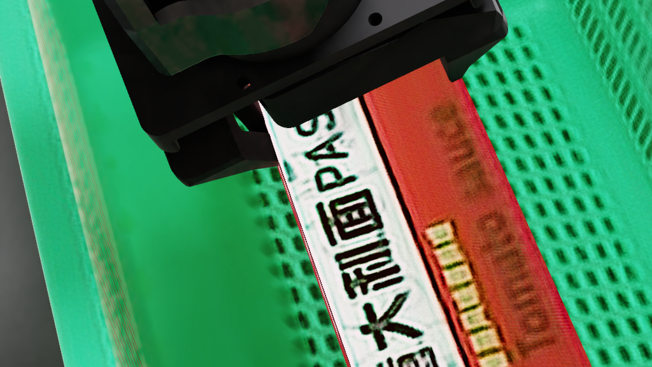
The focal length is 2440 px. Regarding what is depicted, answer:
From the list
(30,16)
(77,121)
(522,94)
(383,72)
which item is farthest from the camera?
(522,94)

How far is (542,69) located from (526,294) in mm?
226

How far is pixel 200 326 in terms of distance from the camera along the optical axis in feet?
2.624

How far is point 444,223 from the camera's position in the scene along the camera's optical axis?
716mm

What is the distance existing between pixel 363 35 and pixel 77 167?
12.9cm

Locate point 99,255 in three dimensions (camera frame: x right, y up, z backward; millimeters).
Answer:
(-67, -21, -725)

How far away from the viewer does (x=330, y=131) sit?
75.2 centimetres

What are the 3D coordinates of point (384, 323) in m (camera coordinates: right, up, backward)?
(0.017, -0.040, -0.694)

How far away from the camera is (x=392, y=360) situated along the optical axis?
684 millimetres

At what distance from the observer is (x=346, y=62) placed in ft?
2.199

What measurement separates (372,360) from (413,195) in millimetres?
63

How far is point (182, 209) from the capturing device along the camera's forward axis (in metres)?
0.840

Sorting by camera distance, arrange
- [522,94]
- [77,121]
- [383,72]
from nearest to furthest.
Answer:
1. [383,72]
2. [77,121]
3. [522,94]

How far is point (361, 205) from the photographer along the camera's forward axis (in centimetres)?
72.8

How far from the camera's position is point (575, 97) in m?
0.894

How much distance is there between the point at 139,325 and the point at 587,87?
8.02 inches

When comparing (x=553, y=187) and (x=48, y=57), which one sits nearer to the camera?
(x=48, y=57)

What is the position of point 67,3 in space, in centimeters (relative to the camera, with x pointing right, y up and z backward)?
(-9.4, 6.5, -88.7)

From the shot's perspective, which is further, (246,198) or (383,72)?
(246,198)

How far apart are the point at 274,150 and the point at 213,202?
0.096 m

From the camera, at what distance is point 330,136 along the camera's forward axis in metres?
0.751

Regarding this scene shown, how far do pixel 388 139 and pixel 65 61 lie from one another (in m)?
0.167

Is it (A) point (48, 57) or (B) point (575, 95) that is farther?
(B) point (575, 95)
